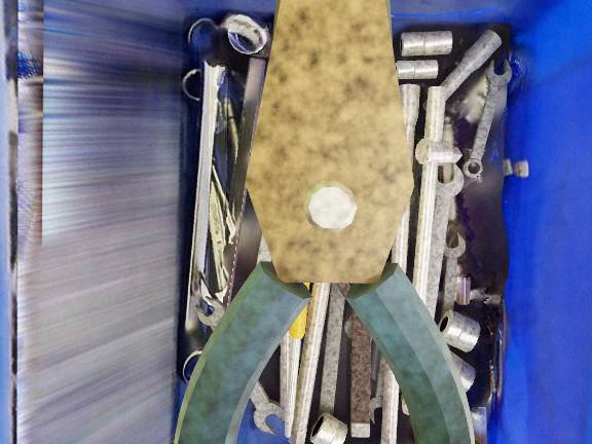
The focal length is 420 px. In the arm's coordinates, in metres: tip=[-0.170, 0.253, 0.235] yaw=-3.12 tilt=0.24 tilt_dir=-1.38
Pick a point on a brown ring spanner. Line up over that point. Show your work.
Brown ring spanner: pixel (359, 374)
Going straight down, the gripper lands at: (340, 269)
Gap right in the picture ≈ 0.015 m
Gap up in the picture ≈ -0.083 m
Picture right, in the arm's axes = (cos(yaw), sin(yaw)) = (cos(-3.12), sin(-3.12)) = (-1.000, -0.022)
Picture up, in the arm's axes = (-sin(yaw), cos(yaw)) = (0.022, -1.000)
Move = gap right × picture right + gap up × picture up = 0.015 × (-1.000, -0.022) + (-0.083) × (0.022, -1.000) = (-0.017, 0.083) m
New position = tip + move = (-0.170, 0.253) + (-0.017, 0.083) = (-0.187, 0.336) m
Length of the move = √((-0.017)² + 0.083²) = 0.085 m
Lined up before the move (within 0.02 m)? 0.085 ≥ 0.02, so no
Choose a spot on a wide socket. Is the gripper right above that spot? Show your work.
Wide socket: pixel (464, 330)
Going straight down, the gripper lands at: (340, 269)
Gap right in the picture ≈ 0.092 m
Gap up in the picture ≈ -0.043 m
Picture right, in the arm's axes = (cos(yaw), sin(yaw)) = (cos(-3.12), sin(-3.12)) = (-1.000, -0.022)
Picture up, in the arm's axes = (-sin(yaw), cos(yaw)) = (0.022, -1.000)
Move = gap right × picture right + gap up × picture up = 0.092 × (-1.000, -0.022) + (-0.043) × (0.022, -1.000) = (-0.093, 0.041) m
New position = tip + move = (-0.170, 0.253) + (-0.093, 0.041) = (-0.263, 0.294) m
Length of the move = √((-0.093)² + 0.041²) = 0.102 m
Lined up (within 0.02 m)? 0.102 ≥ 0.02, so no
